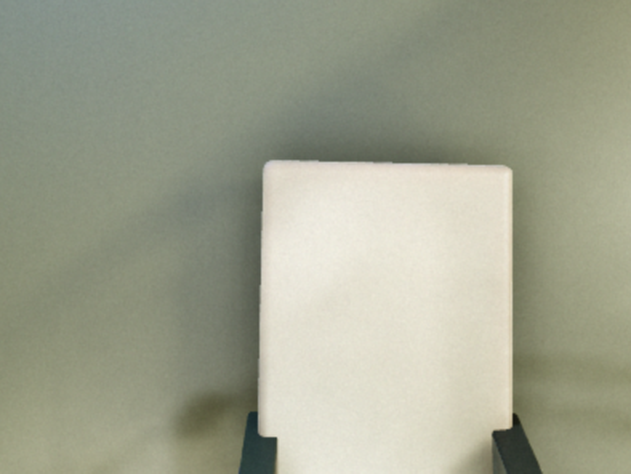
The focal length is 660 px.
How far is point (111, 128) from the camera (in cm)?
16.3
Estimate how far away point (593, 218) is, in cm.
16.2
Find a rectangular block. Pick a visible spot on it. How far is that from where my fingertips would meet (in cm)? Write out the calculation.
Where the fingertips would meet: at (380, 444), depth ≈ 14.3 cm
Rectangular block: at (409, 391), depth ≈ 13.1 cm
Ahead = object depth - fingertip depth = 13.1 - 14.3 = -1.2 cm
Right of the fingertips ≈ 0.5 cm
Down from the fingertips ≈ -1.5 cm
Total distance = sqrt(ahead^2 + right^2 + down^2) = sqrt((-1.2)^2 + 0.5^2 + (-1.5)^2) = 2.0 cm
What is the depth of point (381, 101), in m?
0.164
